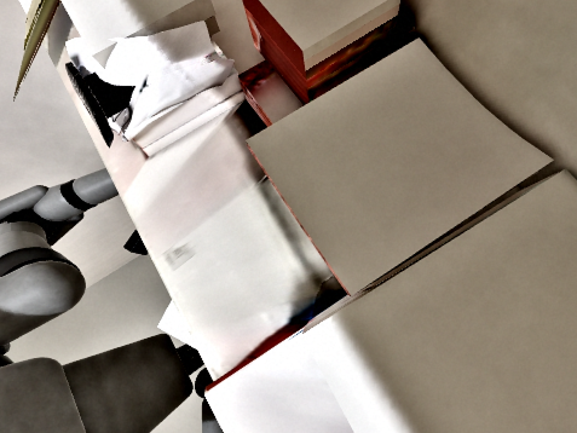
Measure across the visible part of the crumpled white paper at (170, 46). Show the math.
Actual span ≈ 14.3 cm
Edge pixels: (111, 83), (206, 25)
Span in pixels = √((206 − 111)² + (83 − 25)²) = 111 px
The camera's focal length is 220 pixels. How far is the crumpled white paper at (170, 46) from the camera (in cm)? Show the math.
Depth = focal length × actual span / span in pixels = 220 × 14.3 / 111 = 28.3 cm
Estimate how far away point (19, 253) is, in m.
0.329
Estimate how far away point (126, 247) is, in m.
0.421
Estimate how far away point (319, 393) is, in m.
0.245
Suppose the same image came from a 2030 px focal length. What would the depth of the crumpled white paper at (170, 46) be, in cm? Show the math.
Depth = focal length × actual span / span in pixels = 2030 × 14.3 / 111 = 261.5 cm
